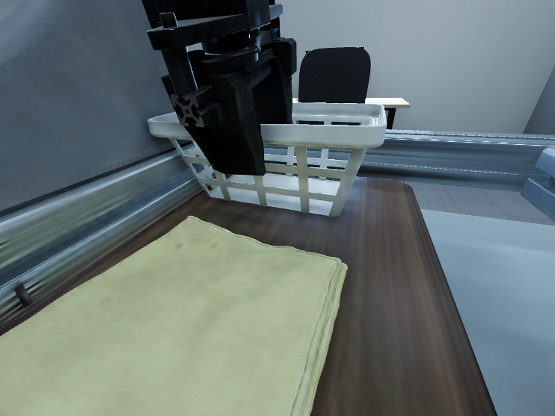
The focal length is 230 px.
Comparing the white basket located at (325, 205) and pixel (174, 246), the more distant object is the white basket located at (325, 205).
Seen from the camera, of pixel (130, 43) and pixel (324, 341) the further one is pixel (130, 43).
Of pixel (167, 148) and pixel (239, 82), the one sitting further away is pixel (167, 148).
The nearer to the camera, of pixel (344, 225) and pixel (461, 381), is pixel (461, 381).
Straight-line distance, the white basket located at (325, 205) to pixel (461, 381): 116 mm.
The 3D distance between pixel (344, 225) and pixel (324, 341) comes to 83 mm.
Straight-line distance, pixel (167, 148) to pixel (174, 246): 86 mm.
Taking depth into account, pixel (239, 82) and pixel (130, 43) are 104 mm apart.
